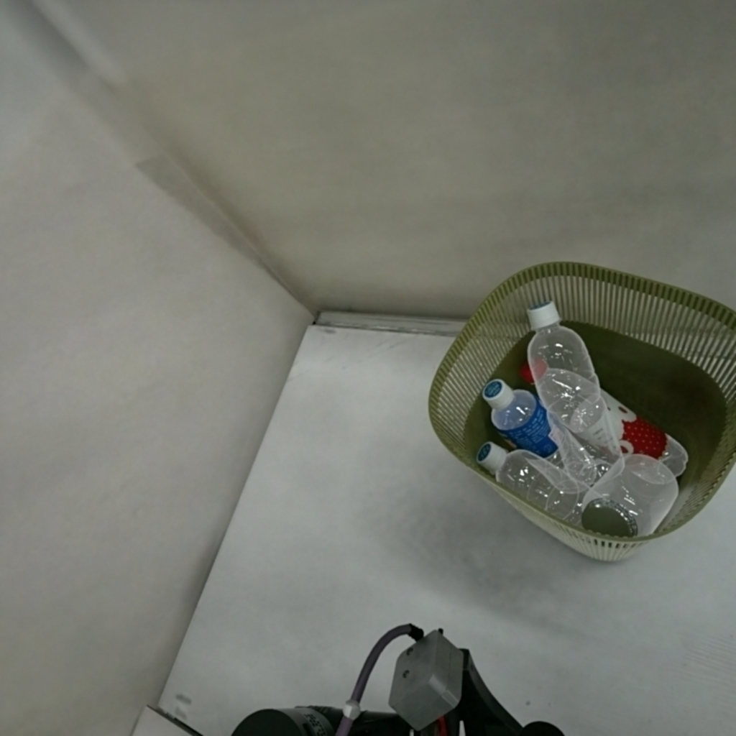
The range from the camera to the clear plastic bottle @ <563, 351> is 526 millimetres.
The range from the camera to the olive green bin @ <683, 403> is 576 millimetres.
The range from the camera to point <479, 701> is 372 millimetres.
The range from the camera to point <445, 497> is 750 millimetres.
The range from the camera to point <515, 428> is 581 millimetres.
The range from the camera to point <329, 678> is 699 millimetres.
